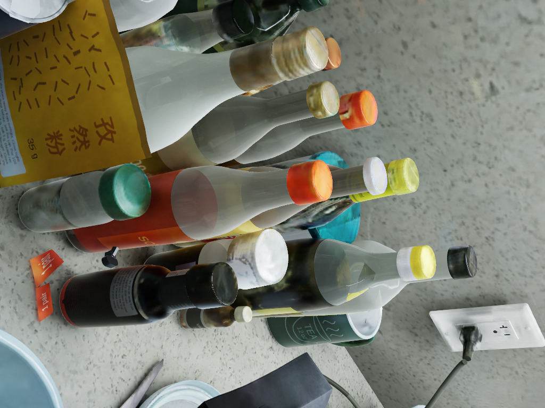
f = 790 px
How wide is the small black sauce bottle located at 123,306 where the fingers would close on it? Roughly is fine. Write numbers in words.
five centimetres
How much is the distance from the socket located at 500,328 to the spice jar located at 67,195? Roughly is fine. Write numbers in words.
fifty-three centimetres
